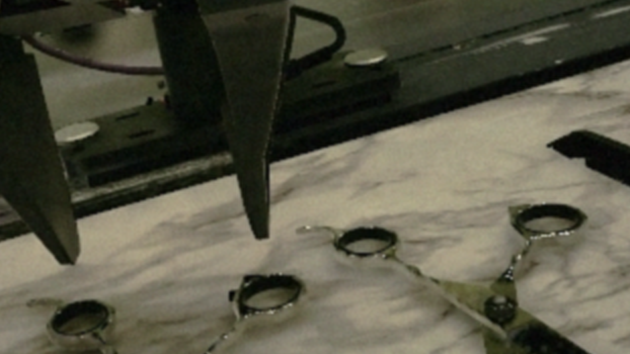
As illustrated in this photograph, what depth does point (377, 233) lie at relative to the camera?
30.8 centimetres

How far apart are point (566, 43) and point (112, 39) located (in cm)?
44.7

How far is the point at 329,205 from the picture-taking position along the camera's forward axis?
350 mm

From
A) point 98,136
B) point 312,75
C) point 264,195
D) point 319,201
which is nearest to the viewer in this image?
point 264,195

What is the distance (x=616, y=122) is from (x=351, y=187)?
0.130 m

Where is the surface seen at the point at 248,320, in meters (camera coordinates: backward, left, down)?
(-0.263, 0.023, 0.048)

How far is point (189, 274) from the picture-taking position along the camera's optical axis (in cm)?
30.8

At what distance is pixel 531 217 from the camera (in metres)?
0.307

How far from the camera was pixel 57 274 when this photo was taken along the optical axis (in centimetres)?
32.4

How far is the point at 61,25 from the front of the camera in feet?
0.860

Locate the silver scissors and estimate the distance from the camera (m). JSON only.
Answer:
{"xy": [499, 312], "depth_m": 0.241}

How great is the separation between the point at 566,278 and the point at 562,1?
404 mm

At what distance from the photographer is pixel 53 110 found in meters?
0.567

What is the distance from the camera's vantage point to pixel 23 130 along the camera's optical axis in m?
0.246

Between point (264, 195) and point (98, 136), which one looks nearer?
point (264, 195)

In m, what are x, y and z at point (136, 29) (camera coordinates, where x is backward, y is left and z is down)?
(-0.815, 0.186, -0.154)

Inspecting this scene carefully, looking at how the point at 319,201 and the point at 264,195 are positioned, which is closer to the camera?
the point at 264,195

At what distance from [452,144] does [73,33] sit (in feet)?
1.925
